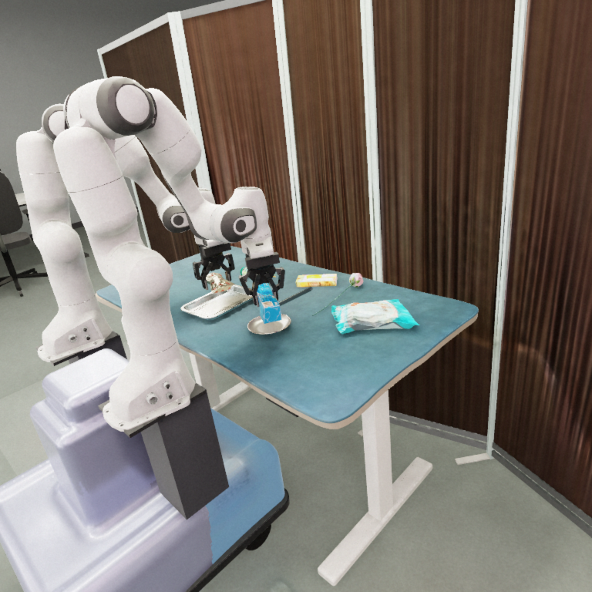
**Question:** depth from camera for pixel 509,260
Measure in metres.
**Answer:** 1.43 metres

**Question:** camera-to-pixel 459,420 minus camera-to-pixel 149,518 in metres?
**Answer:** 0.57 metres

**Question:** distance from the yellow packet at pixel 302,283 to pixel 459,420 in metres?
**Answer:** 0.84 metres

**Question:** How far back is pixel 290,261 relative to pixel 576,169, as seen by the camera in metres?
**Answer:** 0.77 metres

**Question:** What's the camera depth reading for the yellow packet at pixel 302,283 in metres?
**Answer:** 1.65 metres

